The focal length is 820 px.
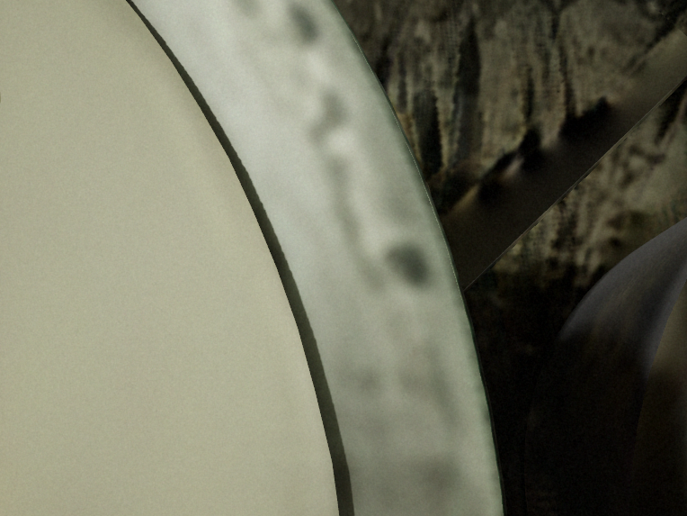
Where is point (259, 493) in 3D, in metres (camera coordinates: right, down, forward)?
(-0.012, 0.033, 0.117)

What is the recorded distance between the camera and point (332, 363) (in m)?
0.123

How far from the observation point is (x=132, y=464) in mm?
121

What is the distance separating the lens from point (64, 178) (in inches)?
5.11

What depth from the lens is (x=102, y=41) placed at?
0.132m

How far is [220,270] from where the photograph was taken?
0.405 feet

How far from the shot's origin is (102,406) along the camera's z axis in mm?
123

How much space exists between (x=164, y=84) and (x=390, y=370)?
5.7 centimetres

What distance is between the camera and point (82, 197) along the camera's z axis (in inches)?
5.07

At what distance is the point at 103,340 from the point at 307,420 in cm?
3.4

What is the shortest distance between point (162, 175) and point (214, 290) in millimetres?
20

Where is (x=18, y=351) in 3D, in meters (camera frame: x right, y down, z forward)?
(-0.050, 0.014, 0.127)

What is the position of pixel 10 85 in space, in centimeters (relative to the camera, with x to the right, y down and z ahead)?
(-5.4, -2.8, 13.4)

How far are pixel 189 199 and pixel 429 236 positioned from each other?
3.7cm

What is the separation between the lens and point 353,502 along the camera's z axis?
11.9 centimetres

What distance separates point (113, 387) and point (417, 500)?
4.8cm

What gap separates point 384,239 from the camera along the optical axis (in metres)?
0.124

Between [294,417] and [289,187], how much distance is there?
1.40 inches
